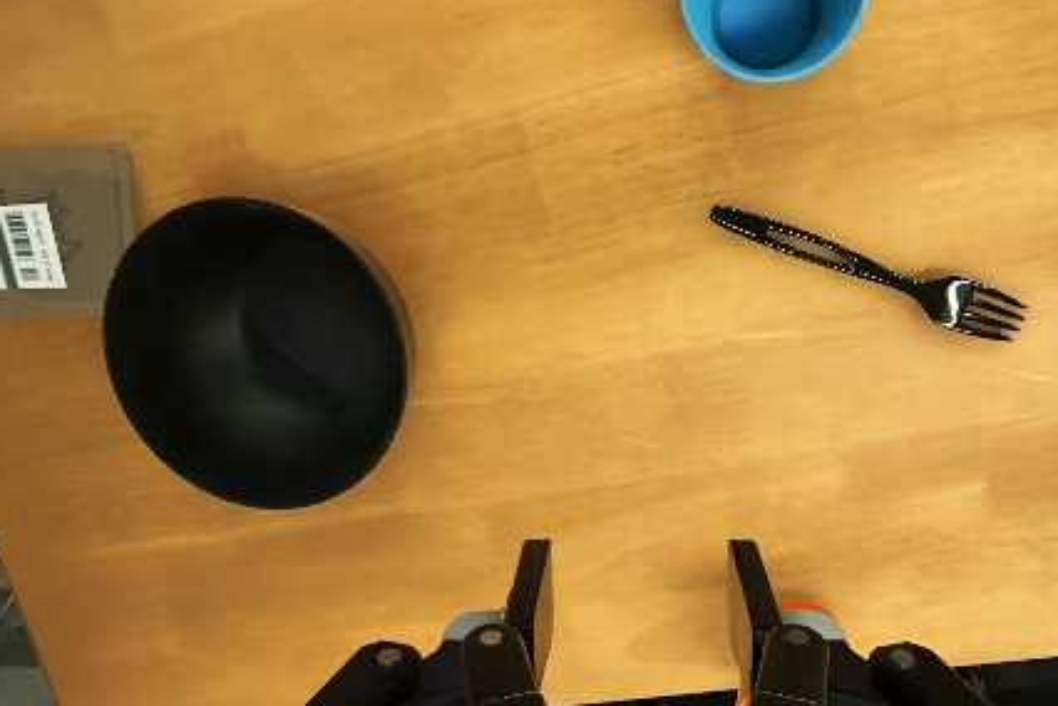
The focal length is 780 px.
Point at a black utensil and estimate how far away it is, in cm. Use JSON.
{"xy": [954, 292], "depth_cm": 40.6}
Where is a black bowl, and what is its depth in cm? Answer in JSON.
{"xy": [237, 366], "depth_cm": 47.6}
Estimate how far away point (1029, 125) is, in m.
0.397
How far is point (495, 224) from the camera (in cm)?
44.5
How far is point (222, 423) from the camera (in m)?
0.465
